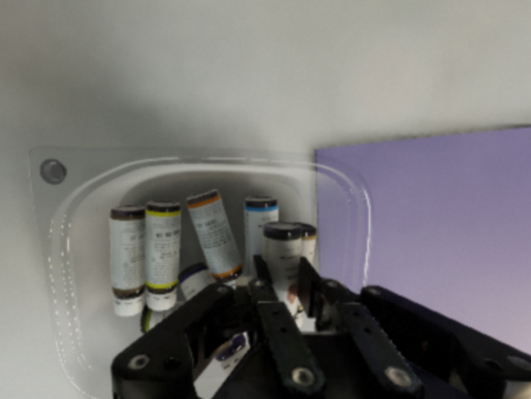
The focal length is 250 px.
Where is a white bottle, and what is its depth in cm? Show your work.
Position in the image: (125, 253)
Edge pixels: (127, 205), (127, 298)
Size in the image = 298 - 205 = 93 px
True size ≈ 6.5 cm
Distance from the camera = focal length * true size / size in the image = 250 * 6.5 / 93 = 17.5 cm
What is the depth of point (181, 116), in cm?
17.9
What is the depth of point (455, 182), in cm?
19.1
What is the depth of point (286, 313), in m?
0.092
